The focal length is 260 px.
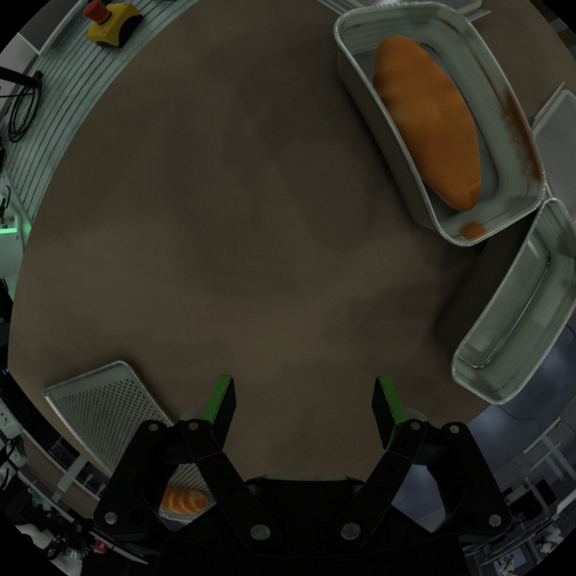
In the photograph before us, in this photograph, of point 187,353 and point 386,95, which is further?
point 187,353

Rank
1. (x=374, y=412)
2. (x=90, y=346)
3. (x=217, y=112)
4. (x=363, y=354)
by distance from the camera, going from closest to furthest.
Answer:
(x=374, y=412) → (x=217, y=112) → (x=363, y=354) → (x=90, y=346)

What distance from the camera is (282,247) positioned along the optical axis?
0.681 ft

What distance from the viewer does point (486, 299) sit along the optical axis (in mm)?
157

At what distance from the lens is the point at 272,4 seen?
0.137 metres

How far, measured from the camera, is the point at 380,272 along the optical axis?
0.209 m

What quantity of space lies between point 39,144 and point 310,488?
0.675m

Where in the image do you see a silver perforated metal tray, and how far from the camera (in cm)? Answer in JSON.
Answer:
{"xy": [119, 373], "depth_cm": 26.1}

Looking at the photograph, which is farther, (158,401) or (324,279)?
(158,401)

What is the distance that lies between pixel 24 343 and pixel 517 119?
2.327 ft

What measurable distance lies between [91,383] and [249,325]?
270 mm

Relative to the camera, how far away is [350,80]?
0.142 meters

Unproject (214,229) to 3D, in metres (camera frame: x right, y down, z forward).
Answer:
(-0.062, -0.049, 0.207)

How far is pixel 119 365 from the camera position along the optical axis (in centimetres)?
25.7

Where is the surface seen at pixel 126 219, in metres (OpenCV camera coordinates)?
(-0.157, -0.065, 0.208)

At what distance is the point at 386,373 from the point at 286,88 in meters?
0.280

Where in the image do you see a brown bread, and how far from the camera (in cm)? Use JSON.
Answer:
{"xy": [181, 500], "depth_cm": 30.7}

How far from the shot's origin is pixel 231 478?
69 mm

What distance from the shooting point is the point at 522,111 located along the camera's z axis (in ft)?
0.336
